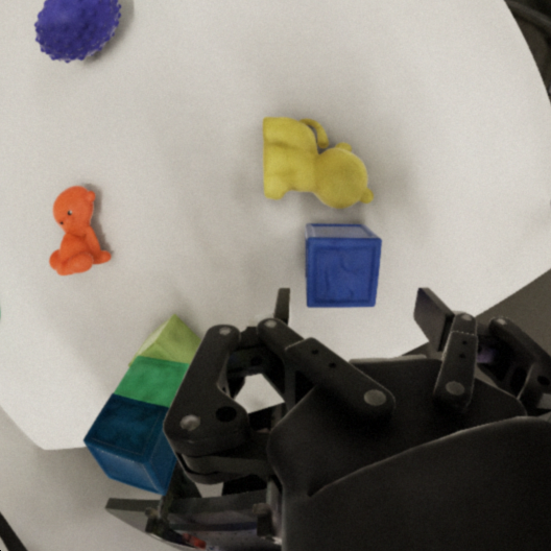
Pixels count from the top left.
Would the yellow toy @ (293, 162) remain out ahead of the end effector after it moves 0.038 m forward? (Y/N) Y.
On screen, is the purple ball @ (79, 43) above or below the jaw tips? Above.
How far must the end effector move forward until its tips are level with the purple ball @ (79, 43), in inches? Roughly 1.4 in.
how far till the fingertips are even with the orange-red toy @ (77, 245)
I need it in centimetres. Roughly 5.3 cm.
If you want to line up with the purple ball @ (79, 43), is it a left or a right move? Left.
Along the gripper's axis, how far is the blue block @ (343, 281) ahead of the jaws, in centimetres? Roughly 3.6 cm.
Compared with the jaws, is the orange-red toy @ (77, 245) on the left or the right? Left.
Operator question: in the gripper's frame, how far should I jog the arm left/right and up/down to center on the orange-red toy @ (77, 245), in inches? 9.5 in left, 0.9 in up.
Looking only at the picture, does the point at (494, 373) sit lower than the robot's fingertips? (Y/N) Y.
